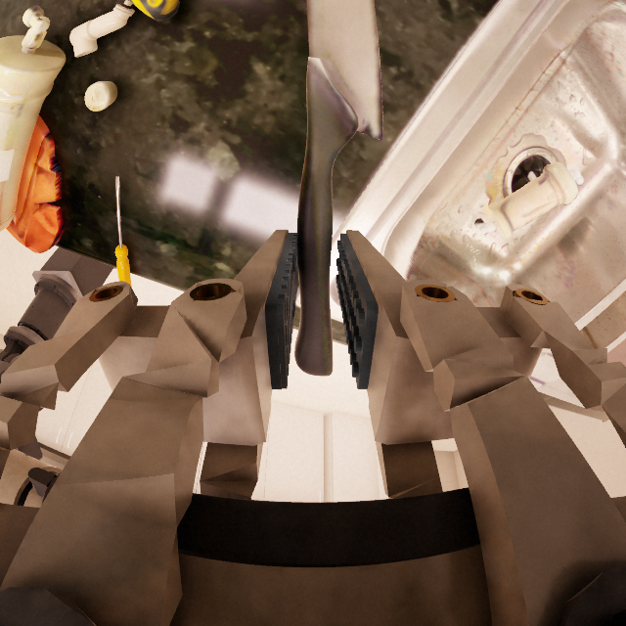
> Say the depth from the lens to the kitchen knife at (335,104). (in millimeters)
Around 63 mm.
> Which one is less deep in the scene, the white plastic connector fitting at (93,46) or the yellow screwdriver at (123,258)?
The white plastic connector fitting is nearer the lens.
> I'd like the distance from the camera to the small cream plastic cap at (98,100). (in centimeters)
13.2 cm.
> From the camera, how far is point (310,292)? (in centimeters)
10.9 cm from the camera.
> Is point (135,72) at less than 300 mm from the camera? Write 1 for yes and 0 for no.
1
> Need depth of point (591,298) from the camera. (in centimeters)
Close to 30.7 cm.
